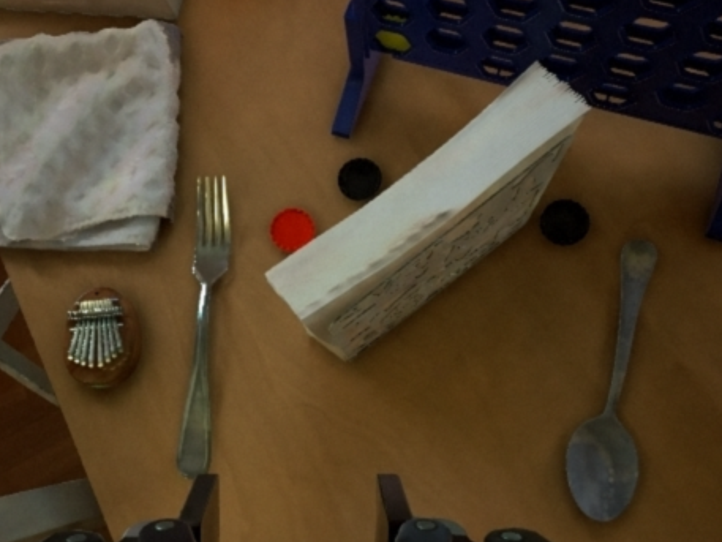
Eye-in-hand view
the black token at (368,176) depth = 488 mm
line length the surface at (635,395) to the small brown thumb piano at (98,331) = 356 mm
the silver fork at (196,419) camera range = 452 mm
measured depth of the white rectangular block at (545,168) = 358 mm
